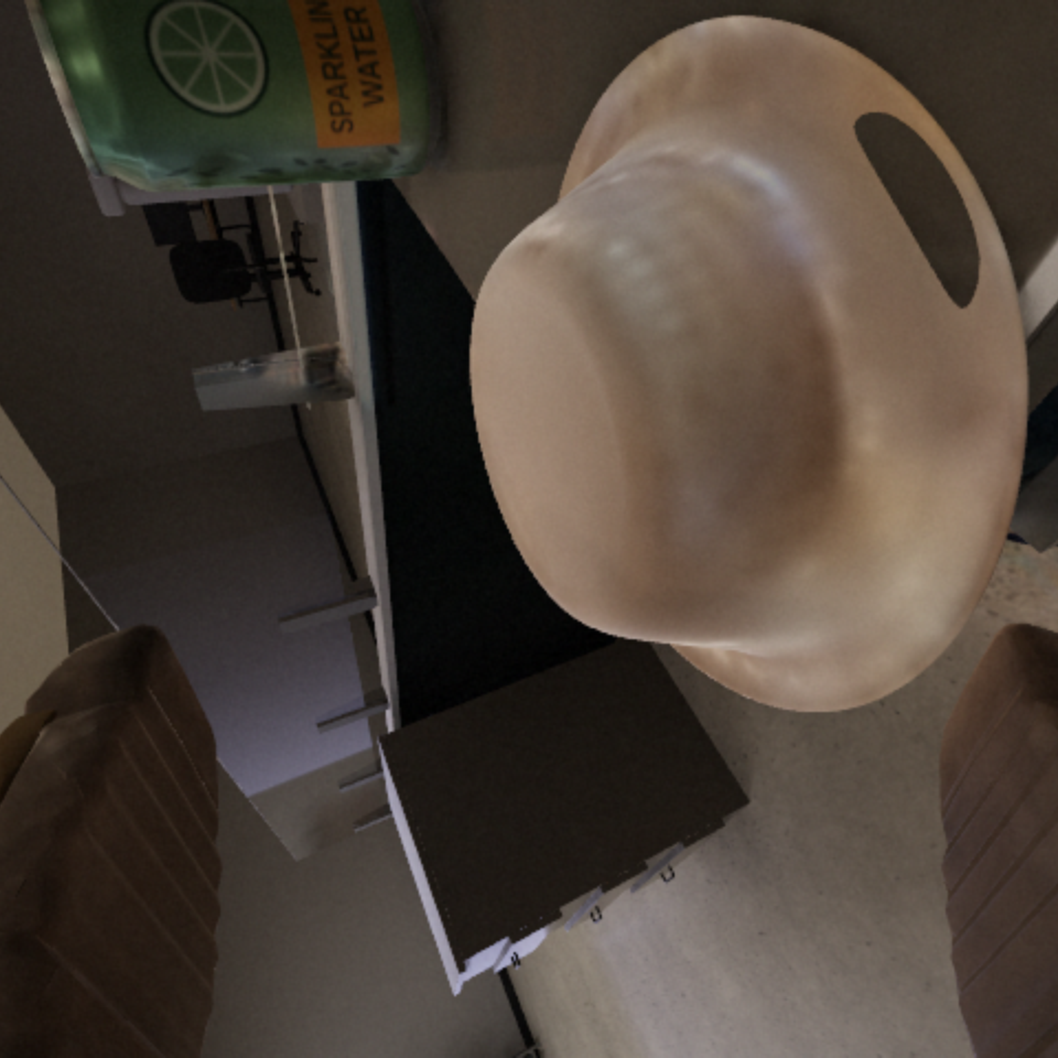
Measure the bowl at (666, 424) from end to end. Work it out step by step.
Actual span ≈ 10.1 cm
Opposite edges: (643, 638), (895, 79)
Apparent span = √((895 - 643)² + (638 - 79)²) = 613 px
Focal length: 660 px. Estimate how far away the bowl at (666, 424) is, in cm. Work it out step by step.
Depth = focal length · actual span / apparent span = 660 · 10.1 / 613 = 10.9 cm
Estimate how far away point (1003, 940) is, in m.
0.073
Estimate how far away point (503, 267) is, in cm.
13.4
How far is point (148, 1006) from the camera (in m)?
0.065
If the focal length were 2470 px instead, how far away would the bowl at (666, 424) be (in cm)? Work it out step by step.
Depth = focal length · actual span / apparent span = 2470 · 10.1 / 613 = 40.7 cm
